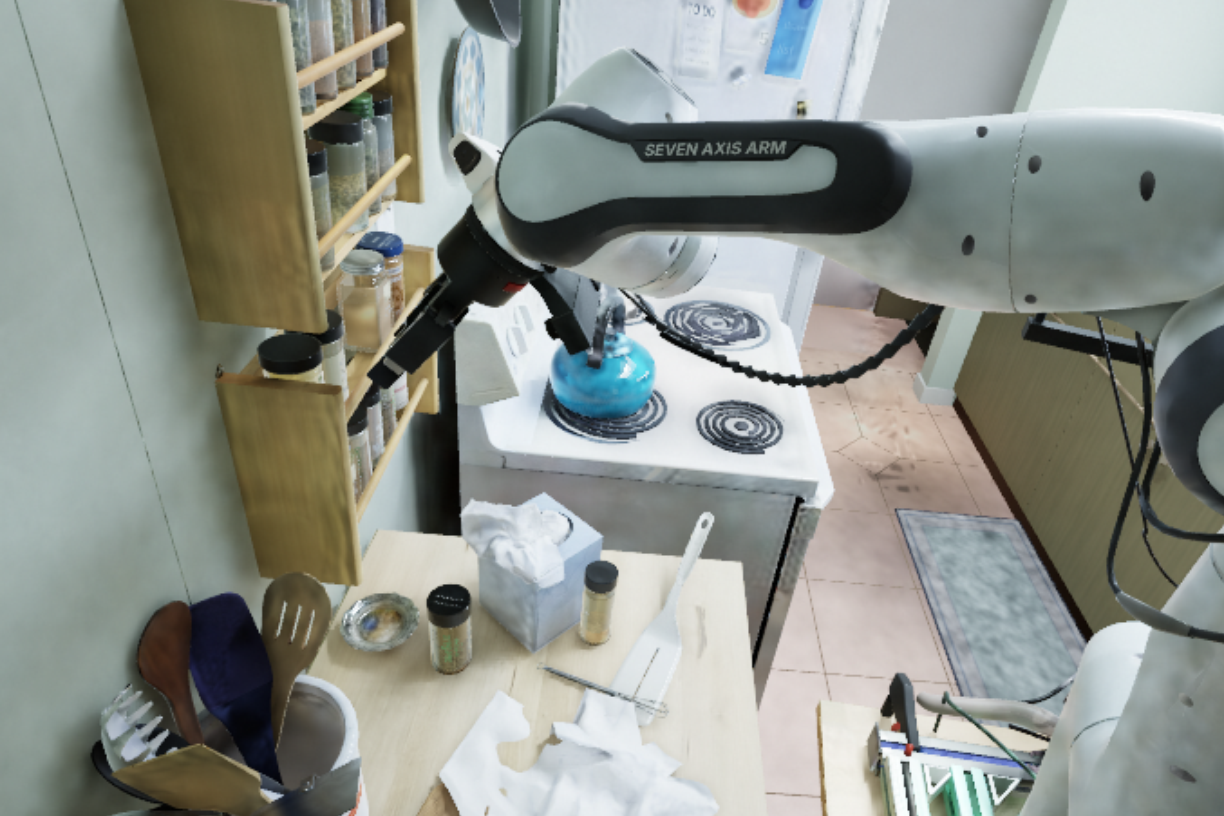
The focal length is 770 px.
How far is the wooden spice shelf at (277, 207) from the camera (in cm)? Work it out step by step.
Physical size ~ 23.2 cm
Opposite edges: (268, 2), (283, 329)
Size in pixels = sqrt((283 - 268)**2 + (329 - 2)**2) = 327 px
Depth = focal length * physical size / size in pixels = 770 * 23.2 / 327 = 54.6 cm
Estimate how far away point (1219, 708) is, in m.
0.452
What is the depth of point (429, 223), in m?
1.245
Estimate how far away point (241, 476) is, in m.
0.691
